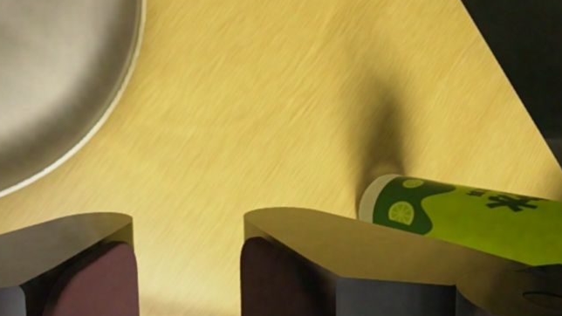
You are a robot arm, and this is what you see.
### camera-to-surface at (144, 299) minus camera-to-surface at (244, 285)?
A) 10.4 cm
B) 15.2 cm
B) 15.2 cm

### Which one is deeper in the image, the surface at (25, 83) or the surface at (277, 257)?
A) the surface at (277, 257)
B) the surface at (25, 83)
B) the surface at (25, 83)

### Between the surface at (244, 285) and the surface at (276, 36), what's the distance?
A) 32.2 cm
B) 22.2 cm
B) 22.2 cm

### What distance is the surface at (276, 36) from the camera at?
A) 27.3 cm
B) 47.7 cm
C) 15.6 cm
A) 27.3 cm

